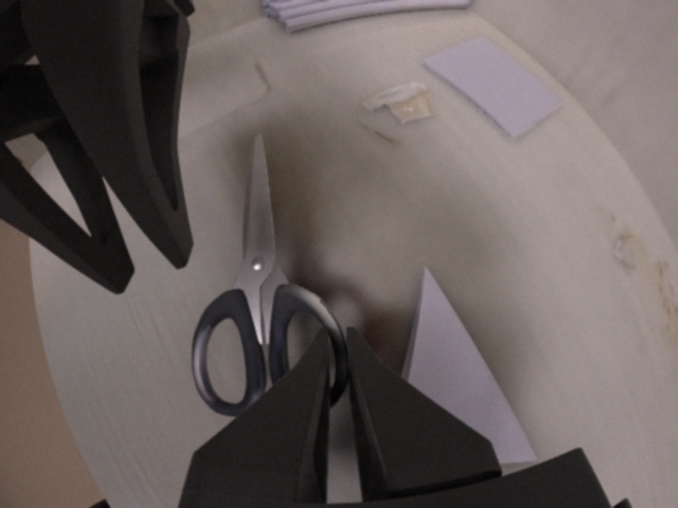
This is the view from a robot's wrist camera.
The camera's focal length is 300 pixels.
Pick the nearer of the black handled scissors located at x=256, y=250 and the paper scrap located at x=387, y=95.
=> The black handled scissors
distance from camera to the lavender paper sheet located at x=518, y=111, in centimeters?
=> 19.2 centimeters
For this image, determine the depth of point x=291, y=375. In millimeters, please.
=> 72 millimeters
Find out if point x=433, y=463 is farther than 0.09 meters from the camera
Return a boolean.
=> False
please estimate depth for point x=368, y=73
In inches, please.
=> 7.9 inches
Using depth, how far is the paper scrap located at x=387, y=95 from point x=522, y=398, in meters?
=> 0.214 meters
